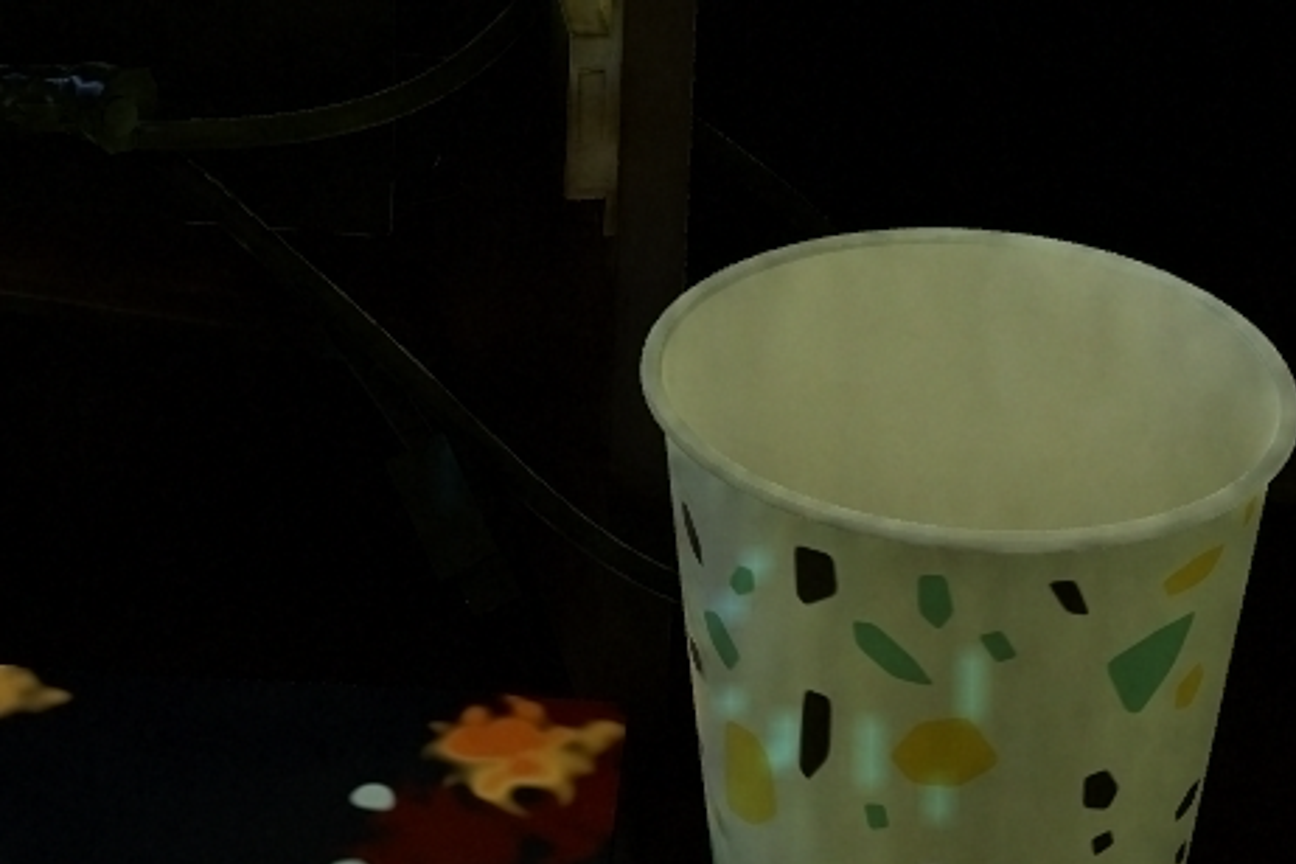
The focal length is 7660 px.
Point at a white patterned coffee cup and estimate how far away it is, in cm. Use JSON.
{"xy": [885, 408], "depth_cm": 109.6}
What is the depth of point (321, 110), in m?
1.112
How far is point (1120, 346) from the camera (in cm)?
108.7
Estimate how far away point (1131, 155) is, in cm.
134.1
